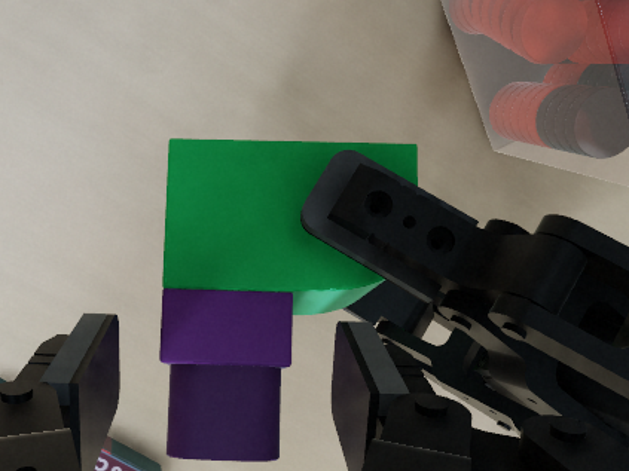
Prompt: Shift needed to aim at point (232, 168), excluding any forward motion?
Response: Roughly 0.0 inches right and 1.4 inches up.

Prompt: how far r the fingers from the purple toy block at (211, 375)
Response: I estimate 0.9 inches.

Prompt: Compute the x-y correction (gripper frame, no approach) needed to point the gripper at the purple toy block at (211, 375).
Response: Move 0.1 inches left and 0.4 inches down.

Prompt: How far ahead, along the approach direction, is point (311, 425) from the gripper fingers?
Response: That'd be 7.8 inches.

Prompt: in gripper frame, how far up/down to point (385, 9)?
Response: The gripper should go 3.3 inches up.

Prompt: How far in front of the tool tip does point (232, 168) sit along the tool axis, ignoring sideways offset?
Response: 1.6 inches forward.

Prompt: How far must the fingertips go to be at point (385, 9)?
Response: The fingertips are 9.0 inches from point (385, 9).

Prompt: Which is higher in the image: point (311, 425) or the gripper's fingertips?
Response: In the image, the gripper's fingertips appear higher than point (311, 425).

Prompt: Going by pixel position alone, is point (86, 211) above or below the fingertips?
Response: Point (86, 211) appears above the fingertips in the shot.

